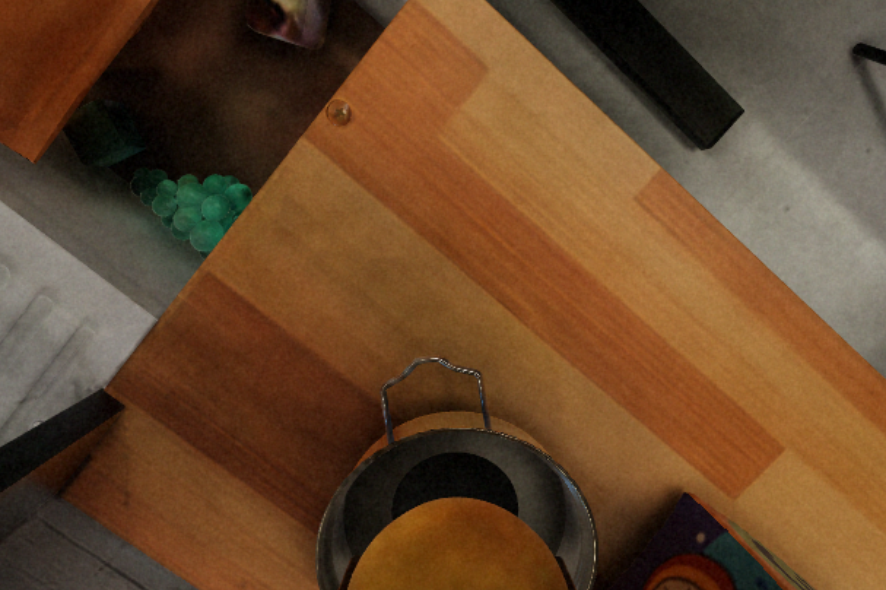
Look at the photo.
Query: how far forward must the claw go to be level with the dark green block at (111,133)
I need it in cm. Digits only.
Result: 9.3
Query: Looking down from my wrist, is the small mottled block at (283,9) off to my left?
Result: Yes.
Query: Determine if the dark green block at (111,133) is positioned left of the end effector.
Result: Yes.
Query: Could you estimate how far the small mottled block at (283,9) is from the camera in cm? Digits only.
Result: 22.7
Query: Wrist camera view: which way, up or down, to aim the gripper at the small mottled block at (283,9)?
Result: up
